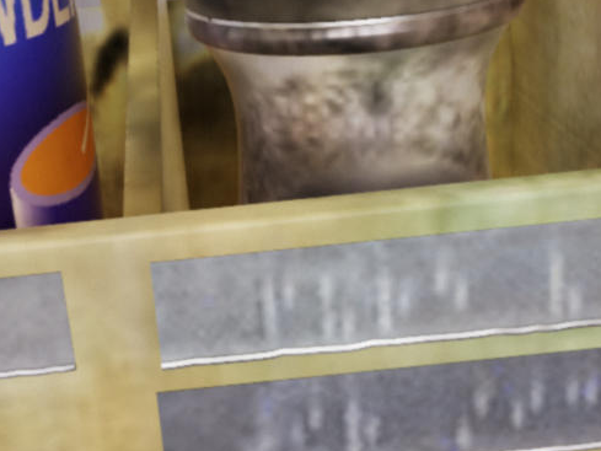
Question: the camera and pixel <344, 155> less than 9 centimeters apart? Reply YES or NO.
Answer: NO

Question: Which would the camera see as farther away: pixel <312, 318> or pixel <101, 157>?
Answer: Pixel <101, 157> is more distant.

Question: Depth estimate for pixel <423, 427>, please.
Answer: Close to 15.4 centimeters.

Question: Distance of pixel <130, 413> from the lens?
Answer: That's 14.9 centimeters.

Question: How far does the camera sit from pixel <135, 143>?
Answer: Approximately 16.8 centimeters.

